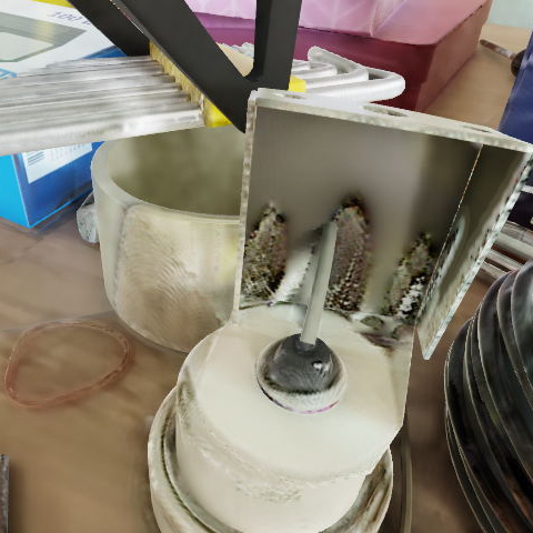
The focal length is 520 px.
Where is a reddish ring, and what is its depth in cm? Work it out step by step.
Pixel: (124, 341)
Edges: (4, 378), (124, 338)
Apparent span = sqrt((124 - 4)^2 + (378 - 338)^2) = 126 px
Actual span: about 3.7 cm
Distance = focal length * actual span / apparent span = 520 * 3.7 / 126 = 15.3 cm
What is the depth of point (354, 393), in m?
0.105
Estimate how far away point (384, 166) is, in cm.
10.2
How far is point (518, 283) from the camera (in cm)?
11.7
